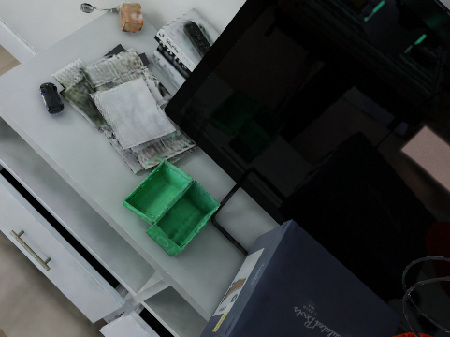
Prompt: What is the true 3D distance from the white paper sheet near [133, 122] to the green open box near [159, 192]?
Response: ~6.6 in.

Prompt: For a 15 in opening, is the green open box near [159, 192] narrow enough? True or false?
Response: True.

